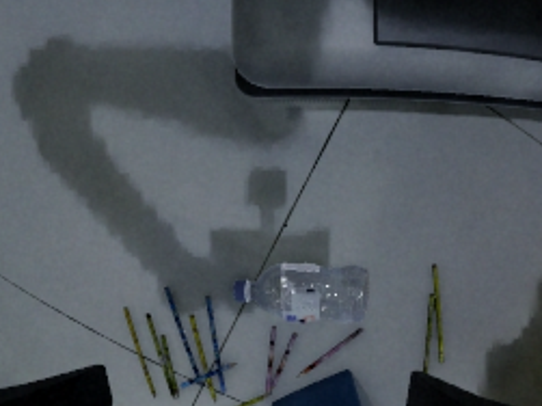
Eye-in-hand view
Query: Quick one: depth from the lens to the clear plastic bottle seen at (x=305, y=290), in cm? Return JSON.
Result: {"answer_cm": 58.1}
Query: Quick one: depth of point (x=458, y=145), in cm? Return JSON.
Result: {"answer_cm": 58.1}
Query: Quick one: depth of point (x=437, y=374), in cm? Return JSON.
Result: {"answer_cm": 65.4}
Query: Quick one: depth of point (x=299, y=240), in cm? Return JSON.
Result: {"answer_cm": 62.4}
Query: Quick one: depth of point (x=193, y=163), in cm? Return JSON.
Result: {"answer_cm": 61.1}
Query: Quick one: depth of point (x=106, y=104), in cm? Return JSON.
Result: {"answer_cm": 60.2}
